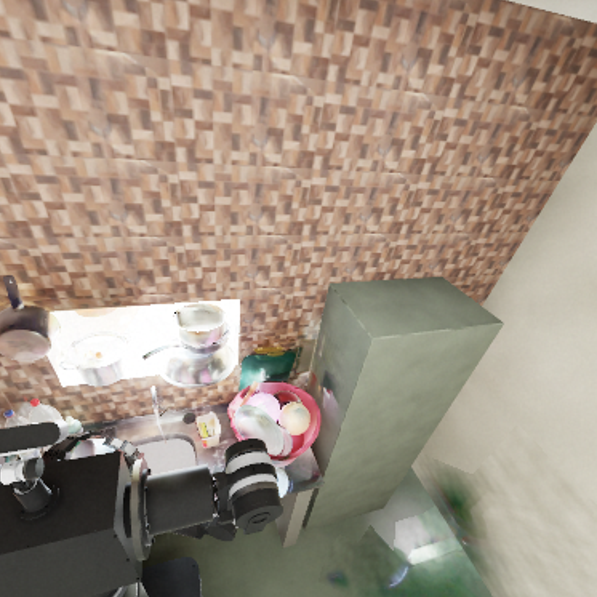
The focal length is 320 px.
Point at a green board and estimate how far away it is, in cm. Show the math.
Pixel: (272, 360)
Opposite edges: (240, 374), (294, 363)
Size in pixels = √((294 - 240)² + (374 - 363)²) = 55 px
Real size ≈ 29.1 cm
Distance = focal length × real size / size in pixels = 320 × 29.1 / 55 = 169.3 cm
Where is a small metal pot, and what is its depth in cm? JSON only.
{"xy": [208, 332], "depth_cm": 141.1}
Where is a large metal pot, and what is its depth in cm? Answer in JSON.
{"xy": [111, 372], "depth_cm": 141.3}
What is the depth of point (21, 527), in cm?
61.9
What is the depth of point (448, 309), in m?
1.376
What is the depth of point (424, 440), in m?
1.837
